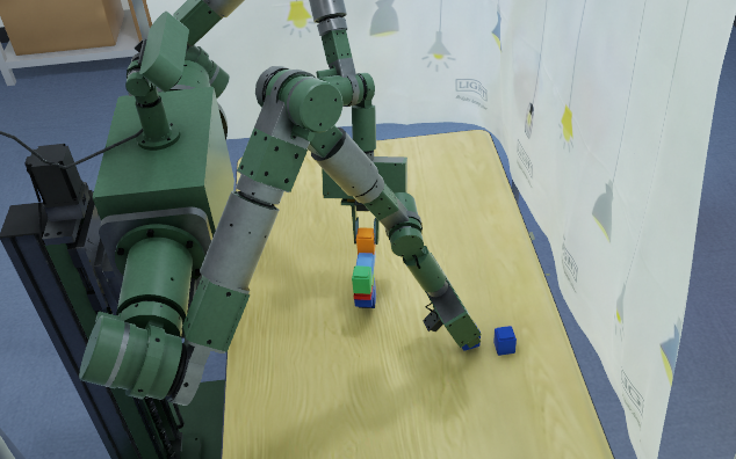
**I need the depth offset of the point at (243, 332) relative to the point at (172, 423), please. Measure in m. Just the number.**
-0.32

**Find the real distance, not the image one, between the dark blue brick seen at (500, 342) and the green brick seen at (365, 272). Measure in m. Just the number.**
0.27

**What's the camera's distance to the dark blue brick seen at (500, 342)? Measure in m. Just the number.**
1.42

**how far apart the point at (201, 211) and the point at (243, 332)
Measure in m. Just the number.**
0.43

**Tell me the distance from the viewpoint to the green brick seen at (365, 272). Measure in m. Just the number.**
1.45

